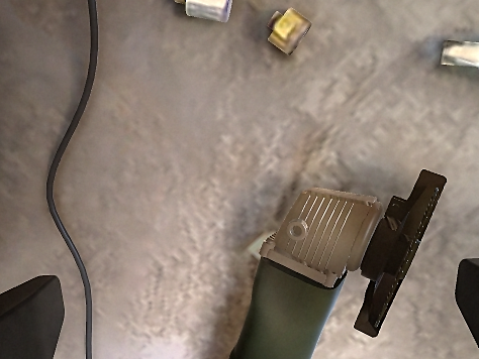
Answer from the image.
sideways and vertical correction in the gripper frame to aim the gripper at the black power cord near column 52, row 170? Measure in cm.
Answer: 14.6 left, then 5.6 down
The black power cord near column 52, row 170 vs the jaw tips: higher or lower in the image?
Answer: higher
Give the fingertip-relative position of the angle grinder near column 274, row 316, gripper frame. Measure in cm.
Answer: 3.3 right, then 14.7 down, then 22.1 forward
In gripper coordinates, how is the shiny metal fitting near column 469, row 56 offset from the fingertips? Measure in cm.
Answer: 16.4 right, then 3.7 up, then 25.6 forward
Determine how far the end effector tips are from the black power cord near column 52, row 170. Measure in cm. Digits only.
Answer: 33.8
